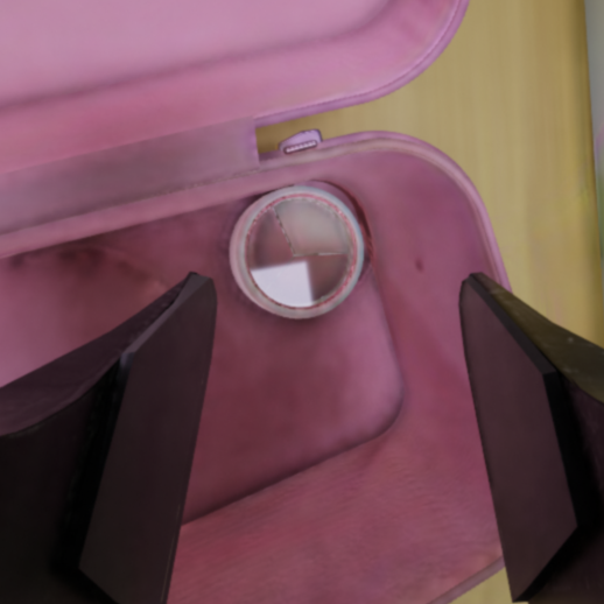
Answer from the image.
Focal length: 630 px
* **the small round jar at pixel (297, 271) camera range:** 0.23 metres
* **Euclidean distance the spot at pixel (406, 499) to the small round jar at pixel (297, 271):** 0.08 metres
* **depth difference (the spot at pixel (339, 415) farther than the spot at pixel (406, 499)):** 0.04 metres
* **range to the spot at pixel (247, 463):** 0.25 metres
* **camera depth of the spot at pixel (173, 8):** 0.15 metres
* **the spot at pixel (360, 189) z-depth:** 0.23 metres
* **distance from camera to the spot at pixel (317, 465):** 0.26 metres
